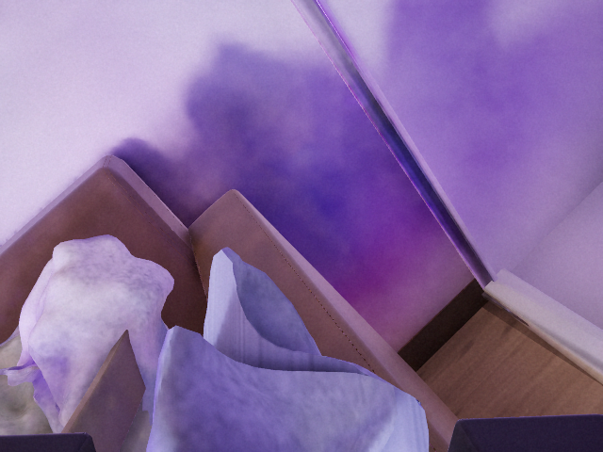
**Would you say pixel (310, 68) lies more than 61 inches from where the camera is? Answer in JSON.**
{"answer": false}

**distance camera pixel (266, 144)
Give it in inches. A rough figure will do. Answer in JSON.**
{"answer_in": 30}

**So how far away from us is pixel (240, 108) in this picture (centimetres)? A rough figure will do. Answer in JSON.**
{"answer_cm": 72}

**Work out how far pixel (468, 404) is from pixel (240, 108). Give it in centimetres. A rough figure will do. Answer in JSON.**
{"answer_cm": 77}

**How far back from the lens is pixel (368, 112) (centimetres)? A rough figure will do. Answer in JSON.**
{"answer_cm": 79}

